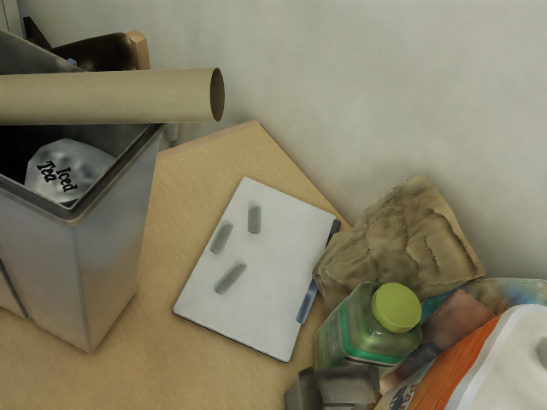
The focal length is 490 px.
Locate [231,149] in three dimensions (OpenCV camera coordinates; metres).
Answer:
(-0.083, -0.107, 0.947)

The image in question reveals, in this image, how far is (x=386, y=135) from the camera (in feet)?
2.485

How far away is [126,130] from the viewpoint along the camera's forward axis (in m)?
0.493

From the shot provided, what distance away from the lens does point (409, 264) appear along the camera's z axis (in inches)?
26.38

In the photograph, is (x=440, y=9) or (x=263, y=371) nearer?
(x=440, y=9)

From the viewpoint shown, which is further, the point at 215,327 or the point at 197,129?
the point at 197,129

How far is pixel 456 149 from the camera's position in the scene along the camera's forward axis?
0.669 meters

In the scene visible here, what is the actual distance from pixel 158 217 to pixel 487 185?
509 mm

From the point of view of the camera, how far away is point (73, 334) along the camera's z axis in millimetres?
614

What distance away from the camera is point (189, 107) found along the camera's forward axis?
0.404m

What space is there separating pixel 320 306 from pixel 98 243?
427 millimetres

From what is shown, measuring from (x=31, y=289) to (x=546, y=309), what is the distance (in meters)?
0.564

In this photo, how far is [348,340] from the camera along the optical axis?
623 mm

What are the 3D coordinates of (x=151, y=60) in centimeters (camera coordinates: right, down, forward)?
(-32.6, -38.8, 130.0)

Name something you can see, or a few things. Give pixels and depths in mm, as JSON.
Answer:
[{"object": "brown tube", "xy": [99, 99], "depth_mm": 415}, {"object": "wooden chair", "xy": [142, 41], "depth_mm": 919}, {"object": "flat white square slab", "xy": [244, 261], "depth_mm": 790}]

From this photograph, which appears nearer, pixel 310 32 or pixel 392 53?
pixel 392 53

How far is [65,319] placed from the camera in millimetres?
576

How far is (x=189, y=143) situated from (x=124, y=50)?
0.207 metres
